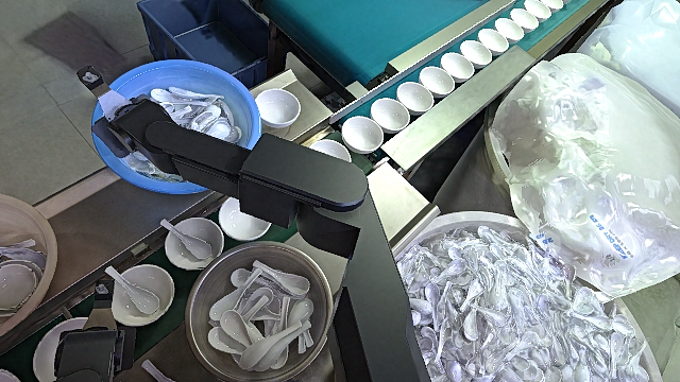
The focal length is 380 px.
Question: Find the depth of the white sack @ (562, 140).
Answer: Its depth is about 124.2 cm.

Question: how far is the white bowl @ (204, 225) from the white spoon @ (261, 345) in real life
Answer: The distance is about 30.7 cm.

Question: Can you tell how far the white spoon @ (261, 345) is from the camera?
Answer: It's 66.0 cm away.

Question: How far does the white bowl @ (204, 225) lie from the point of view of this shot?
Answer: The white bowl @ (204, 225) sits about 83.4 cm away.

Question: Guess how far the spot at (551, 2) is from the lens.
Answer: It's roughly 162.1 cm from the lens.

